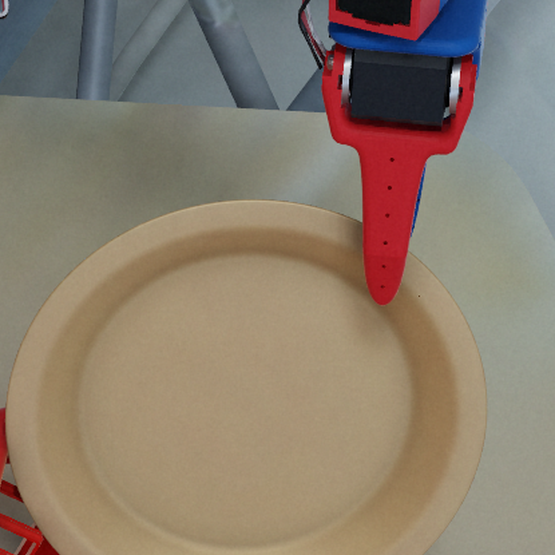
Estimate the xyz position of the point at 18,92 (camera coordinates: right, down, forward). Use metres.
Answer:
(-0.172, -0.123, 1.786)

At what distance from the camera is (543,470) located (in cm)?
118.0

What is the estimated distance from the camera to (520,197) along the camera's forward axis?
1.301 m

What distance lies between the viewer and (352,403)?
0.937 meters

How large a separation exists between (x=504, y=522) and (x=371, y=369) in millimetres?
234

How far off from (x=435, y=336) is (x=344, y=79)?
115mm

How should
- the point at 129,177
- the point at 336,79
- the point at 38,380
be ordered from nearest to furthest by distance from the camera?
the point at 336,79 < the point at 38,380 < the point at 129,177

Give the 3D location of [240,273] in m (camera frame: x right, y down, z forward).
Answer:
(-0.013, -0.001, 0.914)

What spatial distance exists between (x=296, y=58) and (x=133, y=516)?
652 mm

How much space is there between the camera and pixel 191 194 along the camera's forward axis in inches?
46.10

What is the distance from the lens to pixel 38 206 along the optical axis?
111.4cm

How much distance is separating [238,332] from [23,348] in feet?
0.244

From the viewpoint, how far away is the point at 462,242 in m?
1.253

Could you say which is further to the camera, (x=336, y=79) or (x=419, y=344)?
(x=419, y=344)

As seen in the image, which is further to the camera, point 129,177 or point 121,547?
point 129,177

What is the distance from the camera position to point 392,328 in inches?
36.45

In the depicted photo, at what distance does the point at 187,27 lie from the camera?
1.643 metres

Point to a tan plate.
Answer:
[147,421]
